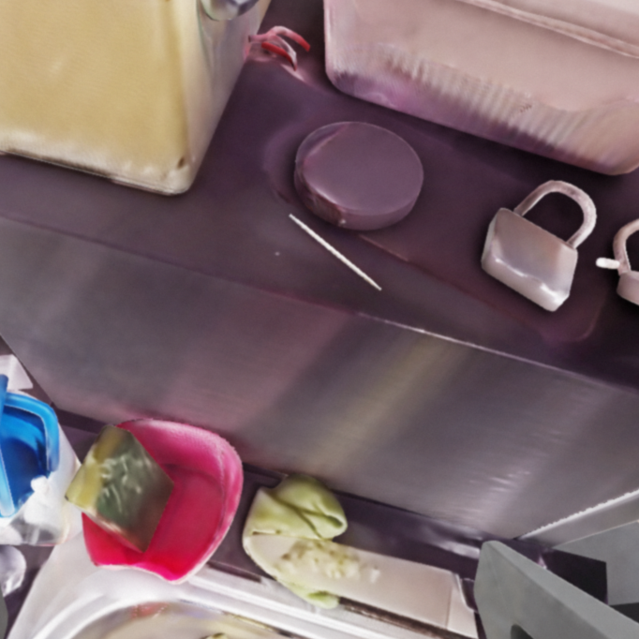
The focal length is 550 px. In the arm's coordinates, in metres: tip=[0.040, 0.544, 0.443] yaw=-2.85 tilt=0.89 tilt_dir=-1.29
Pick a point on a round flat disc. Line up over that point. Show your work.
Round flat disc: pixel (358, 195)
Spot straight below the gripper: (245, 630)
Gap right in the image ≈ 0.062 m
Gap up in the image ≈ 0.188 m
Image right, in the arm's axes = (cos(yaw), sin(yaw)) = (cos(-2.85), sin(-2.85)) = (-0.958, -0.287)
Image up, in the arm's axes = (-sin(yaw), cos(yaw)) = (0.287, -0.958)
Move = gap right × image right + gap up × image up = 0.062 × (-0.958, -0.287) + 0.188 × (0.287, -0.958) = (-0.005, -0.198) m
Target = tip + move = (0.040, 0.544) + (-0.005, -0.198) = (0.035, 0.346) m
Length of the move = √((-0.005)² + (-0.198)²) = 0.198 m
Lined up before the move (within 0.02 m)? 0.198 ≥ 0.02, so no
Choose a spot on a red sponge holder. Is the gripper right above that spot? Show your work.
Red sponge holder: pixel (220, 486)
Spot straight below the gripper: (245, 630)
Gap right in the image ≈ -0.020 m
Gap up in the image ≈ 0.119 m
Image right, in the arm's axes = (cos(yaw), sin(yaw)) = (cos(-2.85), sin(-2.85)) = (-0.958, -0.287)
Image up, in the arm's axes = (-sin(yaw), cos(yaw)) = (0.287, -0.958)
Move = gap right × image right + gap up × image up = -0.020 × (-0.958, -0.287) + 0.119 × (0.287, -0.958) = (0.053, -0.108) m
Target = tip + move = (0.040, 0.544) + (0.053, -0.108) = (0.093, 0.436) m
Length of the move = √(0.053² + (-0.108)²) = 0.120 m
Lined up (within 0.02 m)? 0.120 ≥ 0.02, so no
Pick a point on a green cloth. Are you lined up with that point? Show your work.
Green cloth: pixel (310, 519)
Spot straight below the gripper: (245, 630)
Gap right in the image ≈ 0.059 m
Gap up in the image ≈ 0.081 m
Image right, in the arm's axes = (cos(yaw), sin(yaw)) = (cos(-2.85), sin(-2.85)) = (-0.958, -0.287)
Image up, in the arm's axes = (-sin(yaw), cos(yaw)) = (0.287, -0.958)
Move = gap right × image right + gap up × image up = 0.059 × (-0.958, -0.287) + 0.081 × (0.287, -0.958) = (-0.033, -0.095) m
Target = tip + move = (0.040, 0.544) + (-0.033, -0.095) = (0.007, 0.449) m
Length of the move = √((-0.033)² + (-0.095)²) = 0.101 m
Lined up (within 0.02 m)? 0.101 ≥ 0.02, so no
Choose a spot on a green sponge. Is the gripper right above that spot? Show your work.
Green sponge: pixel (140, 496)
Spot straight below the gripper: (245, 630)
Gap right in the image ≈ -0.084 m
Gap up in the image ≈ 0.102 m
Image right, in the arm's axes = (cos(yaw), sin(yaw)) = (cos(-2.85), sin(-2.85)) = (-0.958, -0.287)
Image up, in the arm's axes = (-sin(yaw), cos(yaw)) = (0.287, -0.958)
Move = gap right × image right + gap up × image up = -0.084 × (-0.958, -0.287) + 0.102 × (0.287, -0.958) = (0.110, -0.074) m
Target = tip + move = (0.040, 0.544) + (0.110, -0.074) = (0.150, 0.470) m
Length of the move = √(0.110² + (-0.074)²) = 0.133 m
Lined up (within 0.02 m)? 0.133 ≥ 0.02, so no
